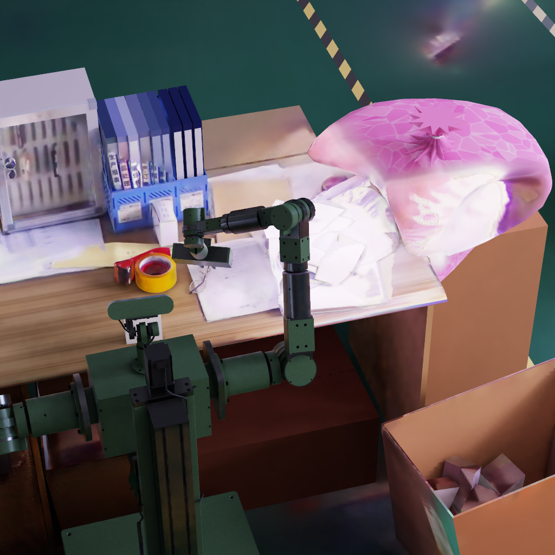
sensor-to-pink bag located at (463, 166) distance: 3.98 m
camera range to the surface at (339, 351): 4.40 m
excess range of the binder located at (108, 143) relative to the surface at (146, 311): 0.58 m
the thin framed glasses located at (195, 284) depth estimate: 3.84 m
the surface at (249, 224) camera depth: 3.46 m
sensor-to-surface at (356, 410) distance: 4.20 m
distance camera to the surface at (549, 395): 4.12 m
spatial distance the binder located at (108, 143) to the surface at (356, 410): 1.10 m
